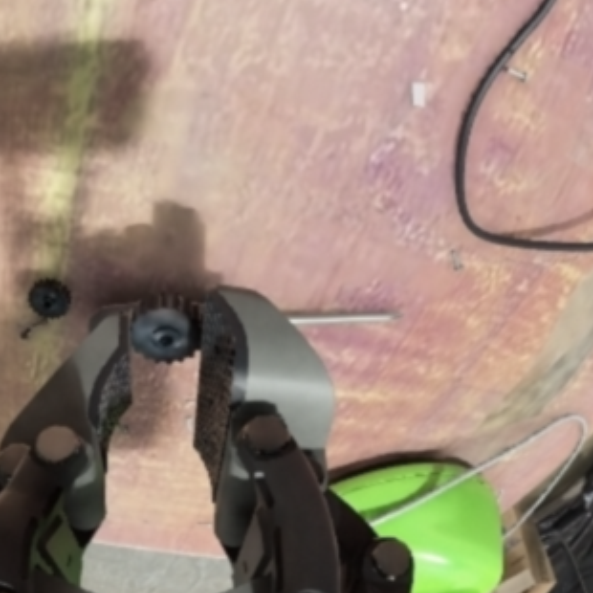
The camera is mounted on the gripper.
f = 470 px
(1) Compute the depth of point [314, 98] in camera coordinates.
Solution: 0.175 metres
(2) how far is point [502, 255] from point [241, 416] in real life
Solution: 0.200 metres
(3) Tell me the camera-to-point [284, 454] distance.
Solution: 0.076 metres
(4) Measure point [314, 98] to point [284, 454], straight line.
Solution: 0.143 metres
